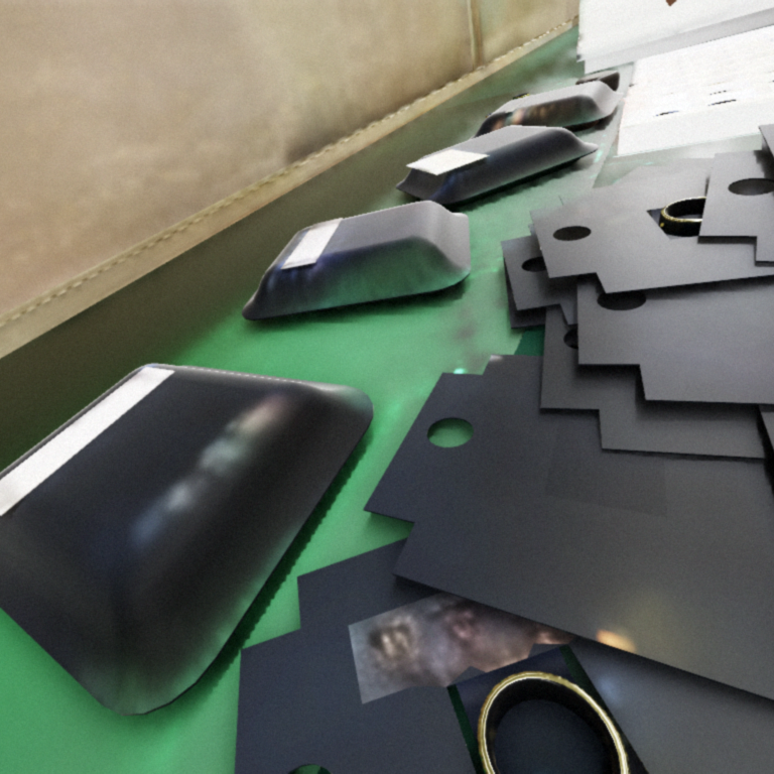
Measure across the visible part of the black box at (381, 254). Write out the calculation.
Physical span: about 12.3 cm
Edge pixels: (265, 273), (469, 241)
Span in the image = sqrt((469 - 265)^2 + (273 - 241)^2) = 206 px
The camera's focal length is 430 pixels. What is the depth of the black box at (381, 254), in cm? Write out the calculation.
Depth = focal length * physical span / span in the image = 430 * 12.3 / 206 = 25.7 cm
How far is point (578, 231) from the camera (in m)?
0.22
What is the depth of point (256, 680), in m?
0.10
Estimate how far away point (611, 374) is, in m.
0.14
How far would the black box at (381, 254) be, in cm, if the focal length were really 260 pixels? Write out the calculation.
Depth = focal length * physical span / span in the image = 260 * 12.3 / 206 = 15.5 cm
